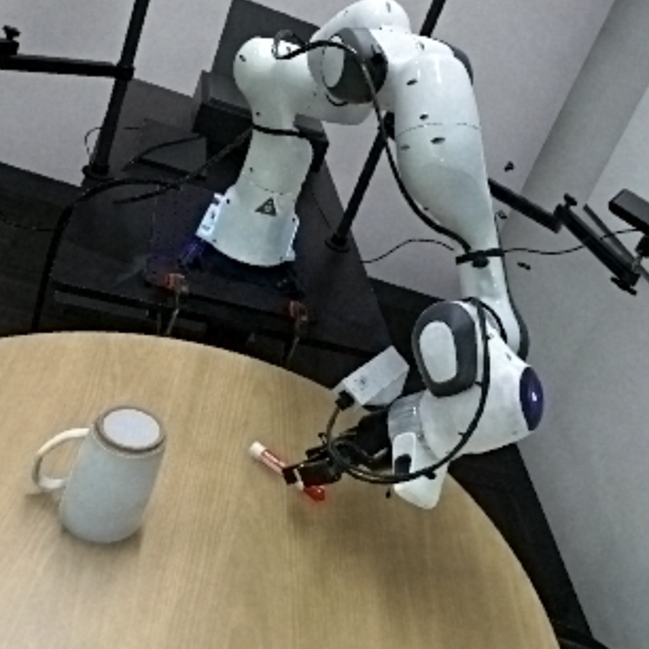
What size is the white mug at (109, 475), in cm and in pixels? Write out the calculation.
Real size ≈ 13.6 cm
Edges: (59, 503), (165, 446)
Size in pixels = √((165 - 59)² + (503 - 446)²) = 120 px
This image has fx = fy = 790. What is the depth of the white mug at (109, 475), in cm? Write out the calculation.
Depth = focal length · real size / size in pixels = 790 · 13.6 / 120 = 89.5 cm
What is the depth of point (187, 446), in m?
1.041
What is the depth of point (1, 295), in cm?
236.0
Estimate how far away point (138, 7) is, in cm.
148.5
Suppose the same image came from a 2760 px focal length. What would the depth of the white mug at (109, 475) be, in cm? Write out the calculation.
Depth = focal length · real size / size in pixels = 2760 · 13.6 / 120 = 312.8 cm
